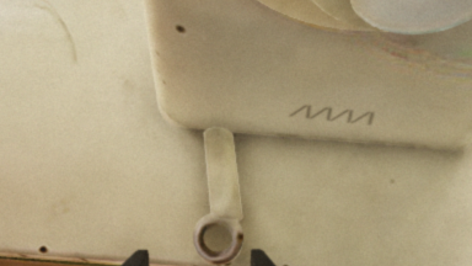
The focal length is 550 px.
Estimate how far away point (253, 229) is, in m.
0.165
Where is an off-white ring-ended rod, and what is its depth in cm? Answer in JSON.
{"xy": [218, 166], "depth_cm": 16.8}
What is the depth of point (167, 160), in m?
0.176
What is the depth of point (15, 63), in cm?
19.5
